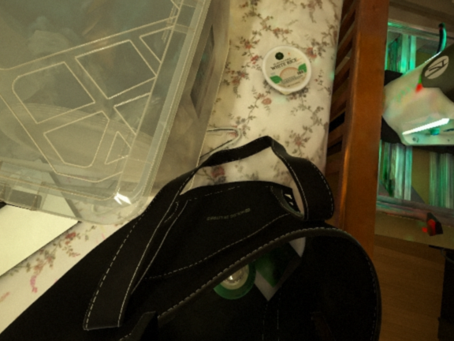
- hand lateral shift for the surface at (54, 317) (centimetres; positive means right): -17.9
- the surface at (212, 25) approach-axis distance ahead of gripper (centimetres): 23.1
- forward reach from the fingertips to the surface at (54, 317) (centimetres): 5.4
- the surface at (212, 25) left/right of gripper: left
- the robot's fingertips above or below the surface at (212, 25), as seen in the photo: below
